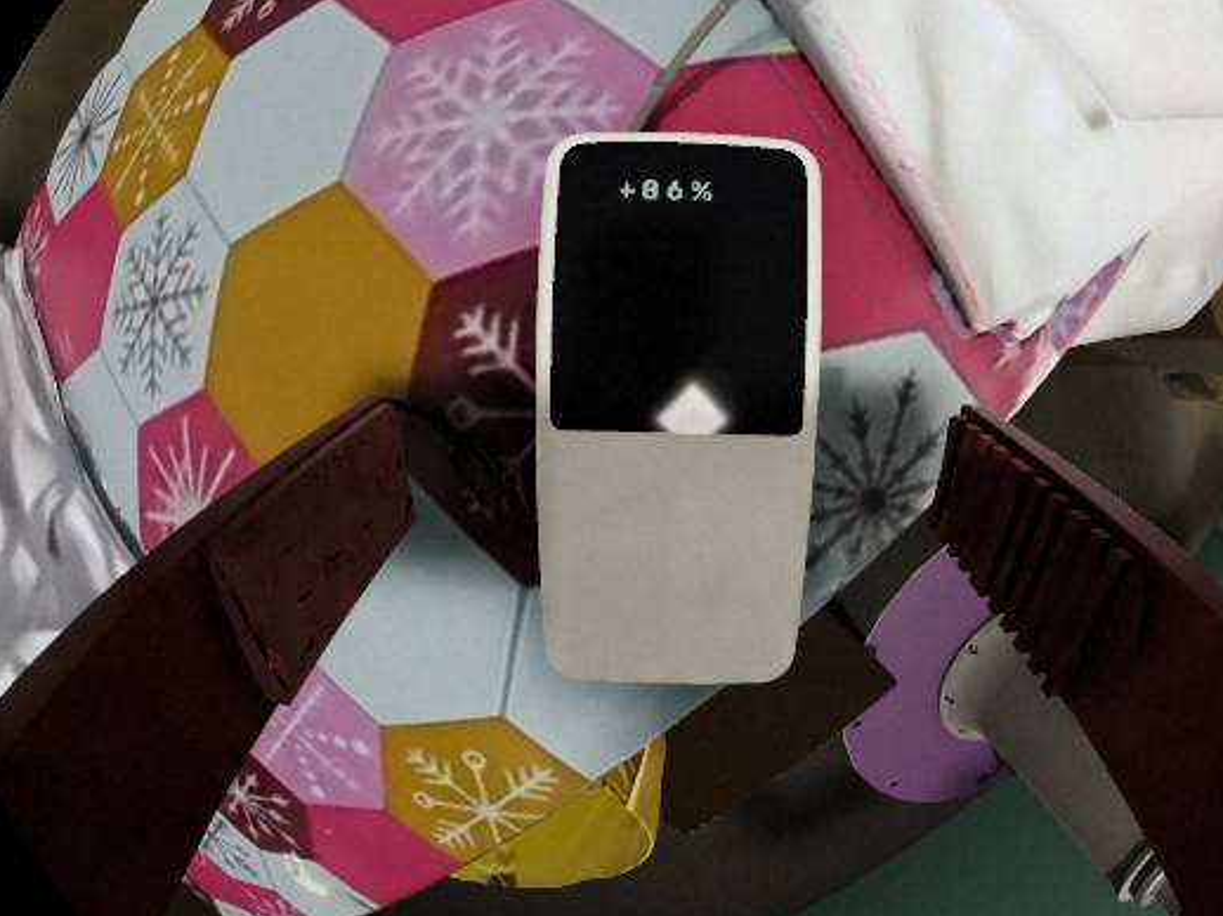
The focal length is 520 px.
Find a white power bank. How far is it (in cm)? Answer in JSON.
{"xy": [636, 428], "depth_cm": 11.9}
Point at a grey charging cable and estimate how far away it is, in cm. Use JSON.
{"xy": [716, 10], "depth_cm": 9.1}
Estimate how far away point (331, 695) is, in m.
0.164
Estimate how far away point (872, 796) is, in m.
1.038
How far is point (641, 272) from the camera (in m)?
0.113
